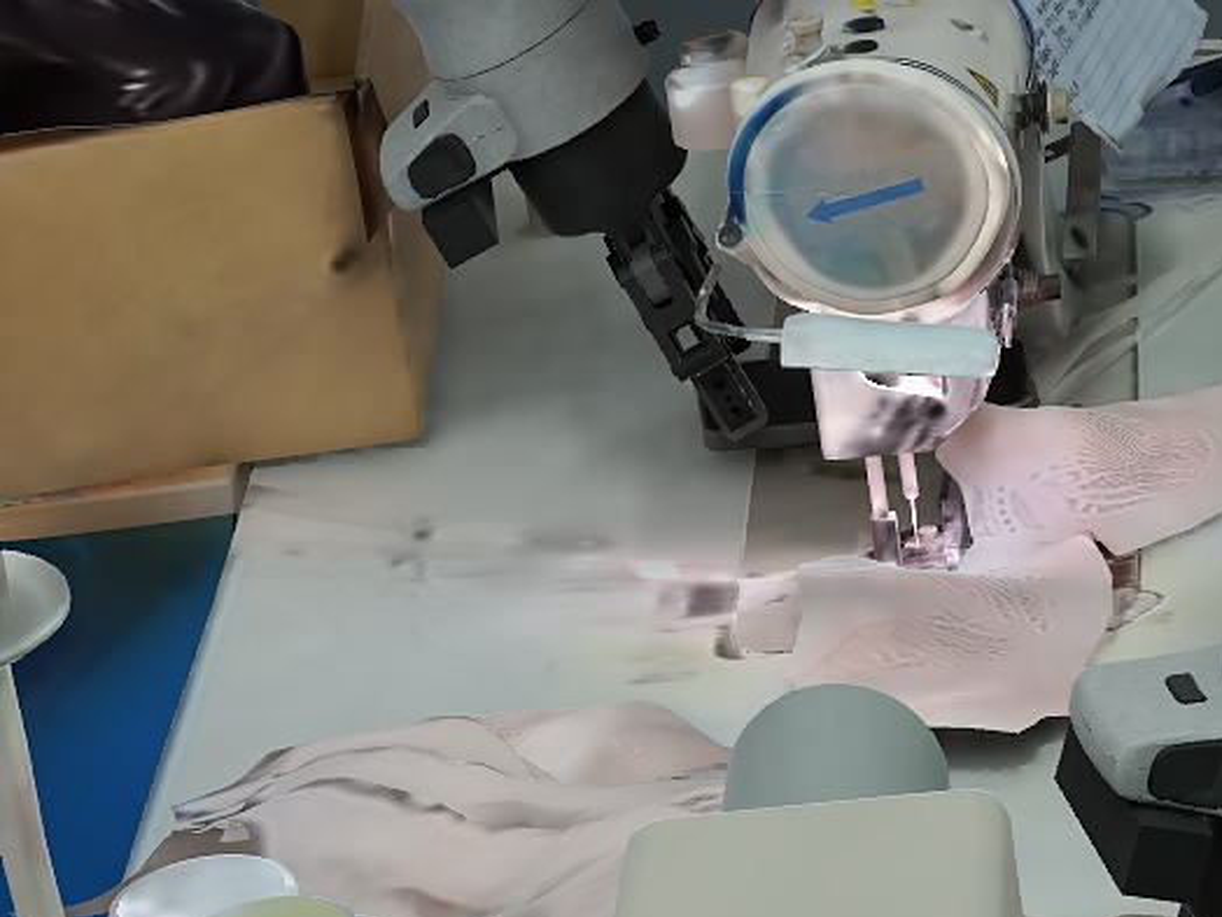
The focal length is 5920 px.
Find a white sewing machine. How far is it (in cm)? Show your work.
Pixel: (866, 234)
Opposite edges: (741, 122), (990, 247)
Span in the image = √((990 − 741)² + (247 − 122)²) = 279 px
Physical span ≈ 11.6 cm
Distance from the camera = focal length × physical span / span in the image = 5920 × 11.6 / 279 = 246.1 cm
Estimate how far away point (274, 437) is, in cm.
278.1
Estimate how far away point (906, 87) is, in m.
2.437
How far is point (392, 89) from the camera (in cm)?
285.2
